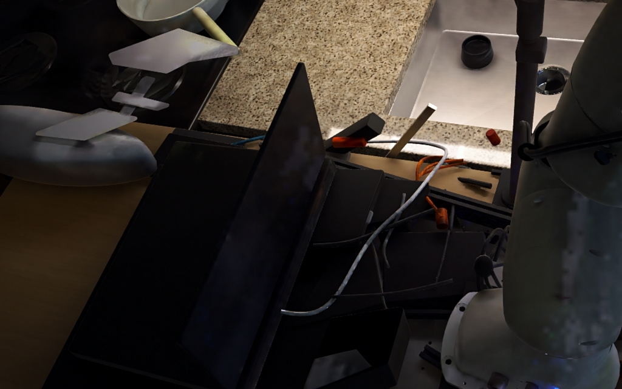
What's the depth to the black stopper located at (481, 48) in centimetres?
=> 159.1 centimetres
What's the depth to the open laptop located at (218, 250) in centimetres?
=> 79.3 centimetres
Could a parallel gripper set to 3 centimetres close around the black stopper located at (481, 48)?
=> no
